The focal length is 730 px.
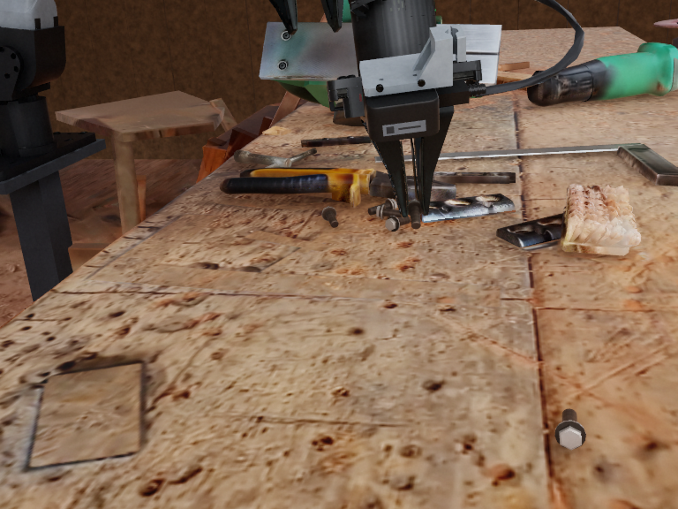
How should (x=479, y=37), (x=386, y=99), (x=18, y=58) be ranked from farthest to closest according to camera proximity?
(x=479, y=37) → (x=18, y=58) → (x=386, y=99)

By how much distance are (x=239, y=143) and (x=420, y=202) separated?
43.91 inches

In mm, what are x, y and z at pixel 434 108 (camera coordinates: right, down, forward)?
(55, -84, 420)

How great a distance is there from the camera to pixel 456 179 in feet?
2.40

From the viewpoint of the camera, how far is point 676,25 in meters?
1.08

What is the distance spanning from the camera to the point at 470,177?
0.73m

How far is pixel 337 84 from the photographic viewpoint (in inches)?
18.85

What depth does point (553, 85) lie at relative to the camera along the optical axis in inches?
41.79

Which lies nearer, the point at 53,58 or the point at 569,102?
the point at 53,58

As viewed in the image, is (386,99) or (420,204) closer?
(386,99)

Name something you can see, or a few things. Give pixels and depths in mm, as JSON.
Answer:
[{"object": "bumpy rectangular block", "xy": [598, 219], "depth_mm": 537}, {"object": "black metal plate", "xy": [533, 232], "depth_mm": 573}, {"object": "metal square ruler", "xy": [645, 166], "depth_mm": 718}, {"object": "yellow black pliers", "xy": [286, 179], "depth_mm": 693}]

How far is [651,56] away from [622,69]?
0.05 metres

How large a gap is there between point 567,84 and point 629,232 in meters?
0.60

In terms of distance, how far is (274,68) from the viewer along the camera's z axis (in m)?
0.99

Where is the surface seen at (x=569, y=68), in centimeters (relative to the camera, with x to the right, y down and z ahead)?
(34.1, -27.5, 108.5)

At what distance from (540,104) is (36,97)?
68.7 centimetres

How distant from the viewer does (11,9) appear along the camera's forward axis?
770mm

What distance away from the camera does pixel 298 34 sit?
1.00 m
